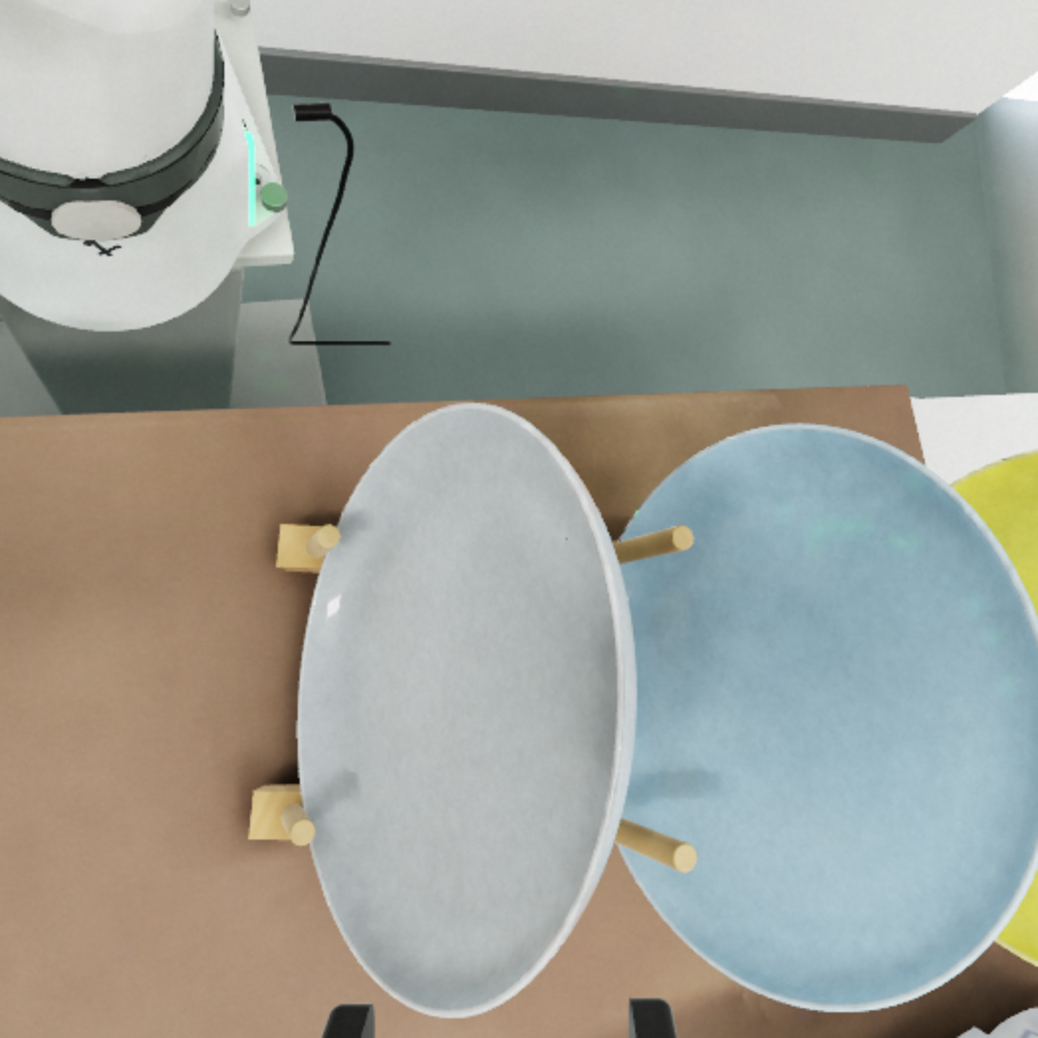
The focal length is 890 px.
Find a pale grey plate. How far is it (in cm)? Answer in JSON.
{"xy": [473, 864], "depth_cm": 27.5}
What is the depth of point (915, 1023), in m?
0.43
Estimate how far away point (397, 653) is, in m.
0.33
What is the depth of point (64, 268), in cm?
42.4
